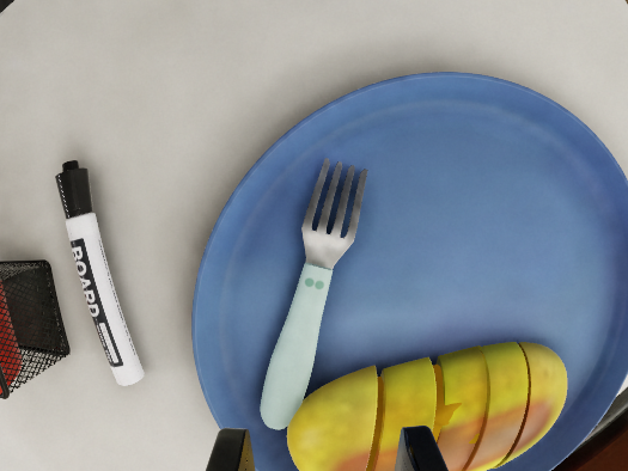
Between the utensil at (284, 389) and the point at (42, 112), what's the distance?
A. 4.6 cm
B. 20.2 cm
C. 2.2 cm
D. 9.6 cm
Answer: B
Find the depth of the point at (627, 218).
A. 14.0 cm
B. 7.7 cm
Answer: A
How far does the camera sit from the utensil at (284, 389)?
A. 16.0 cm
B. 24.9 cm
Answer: A
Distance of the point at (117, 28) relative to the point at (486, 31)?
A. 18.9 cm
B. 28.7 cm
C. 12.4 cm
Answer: A
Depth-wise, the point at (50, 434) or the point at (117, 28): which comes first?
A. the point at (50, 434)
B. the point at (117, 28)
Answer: B
